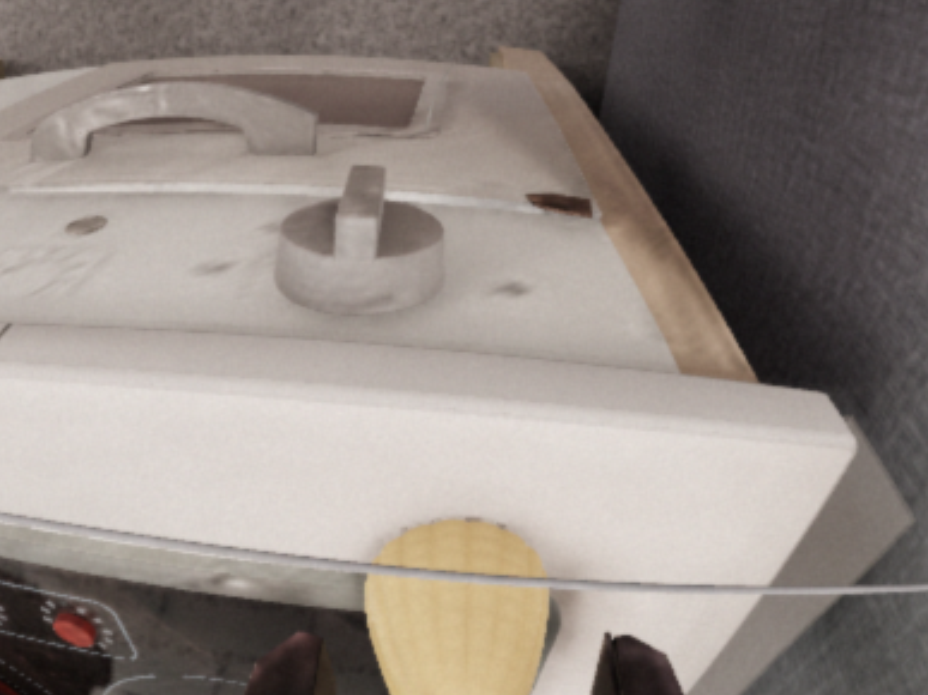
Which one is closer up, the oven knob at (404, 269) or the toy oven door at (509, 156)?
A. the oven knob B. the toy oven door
A
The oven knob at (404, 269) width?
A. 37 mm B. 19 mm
A
